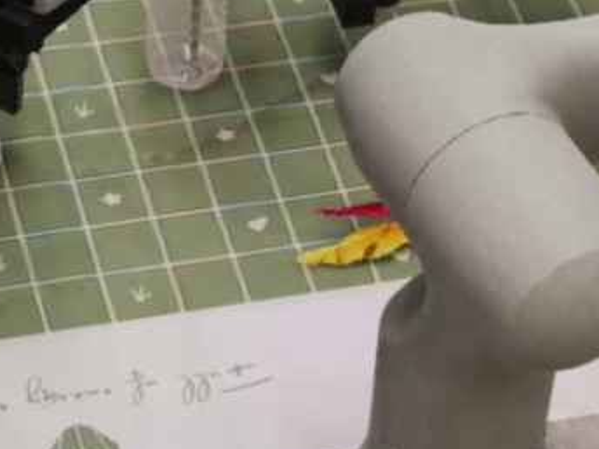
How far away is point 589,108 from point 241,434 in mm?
433

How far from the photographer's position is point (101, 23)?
2414 mm

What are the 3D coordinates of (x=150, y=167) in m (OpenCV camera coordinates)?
(-0.110, -0.042, 2.299)

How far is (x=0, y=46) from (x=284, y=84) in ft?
0.826

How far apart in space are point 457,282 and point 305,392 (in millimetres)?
428

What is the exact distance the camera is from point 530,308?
5.564 feet

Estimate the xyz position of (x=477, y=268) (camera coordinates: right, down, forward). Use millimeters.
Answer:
(99, 25, 1715)

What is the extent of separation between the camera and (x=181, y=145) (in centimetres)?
231.9

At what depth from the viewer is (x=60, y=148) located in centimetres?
230.9

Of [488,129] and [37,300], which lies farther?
[37,300]

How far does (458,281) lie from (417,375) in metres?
0.124

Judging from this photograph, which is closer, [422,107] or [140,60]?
[422,107]

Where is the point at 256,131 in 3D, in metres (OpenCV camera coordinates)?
(-0.032, -0.070, 2.334)

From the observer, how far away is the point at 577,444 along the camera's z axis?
2163 mm

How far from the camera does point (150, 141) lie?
2.320 m

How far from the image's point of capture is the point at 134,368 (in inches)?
84.75

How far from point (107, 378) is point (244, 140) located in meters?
0.265

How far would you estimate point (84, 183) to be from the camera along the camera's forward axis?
7.492ft

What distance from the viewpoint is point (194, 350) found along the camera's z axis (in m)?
2.167

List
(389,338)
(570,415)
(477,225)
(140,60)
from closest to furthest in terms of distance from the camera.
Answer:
(477,225), (389,338), (570,415), (140,60)

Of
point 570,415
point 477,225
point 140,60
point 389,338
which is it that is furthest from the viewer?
point 140,60

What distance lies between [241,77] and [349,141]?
1.838ft

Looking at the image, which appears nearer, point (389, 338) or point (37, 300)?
point (389, 338)
